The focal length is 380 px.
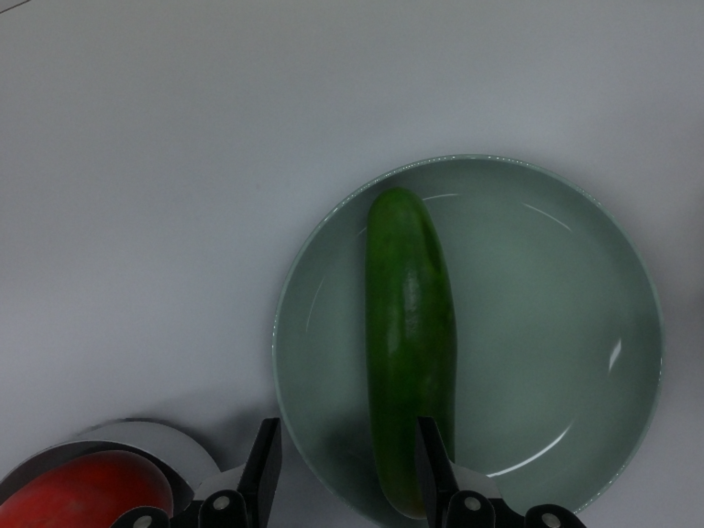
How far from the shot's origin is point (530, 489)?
0.689 feet

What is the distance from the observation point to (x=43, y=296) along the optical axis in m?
0.23

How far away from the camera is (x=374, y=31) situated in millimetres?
217

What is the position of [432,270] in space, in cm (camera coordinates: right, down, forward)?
(3.7, 0.3, 17.8)

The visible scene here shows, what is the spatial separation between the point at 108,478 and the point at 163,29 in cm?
23.9

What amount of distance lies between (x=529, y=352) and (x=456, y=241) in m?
0.07

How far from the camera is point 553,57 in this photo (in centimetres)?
21.5

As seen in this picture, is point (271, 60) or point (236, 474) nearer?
point (236, 474)

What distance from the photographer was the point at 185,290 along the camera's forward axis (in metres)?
0.22

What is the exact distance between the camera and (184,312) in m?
0.22

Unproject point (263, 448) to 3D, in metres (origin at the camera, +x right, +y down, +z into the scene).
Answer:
(-0.030, 0.062, 0.128)

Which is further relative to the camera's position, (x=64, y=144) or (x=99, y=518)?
(x=64, y=144)

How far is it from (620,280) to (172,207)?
0.25 meters

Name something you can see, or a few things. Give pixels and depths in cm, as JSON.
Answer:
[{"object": "green cucumber", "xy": [421, 349], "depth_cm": 17.4}]

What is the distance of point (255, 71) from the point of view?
21.9cm

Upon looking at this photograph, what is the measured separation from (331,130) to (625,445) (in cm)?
22.9

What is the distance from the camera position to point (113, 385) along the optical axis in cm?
22.6

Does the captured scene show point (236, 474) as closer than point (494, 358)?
Yes
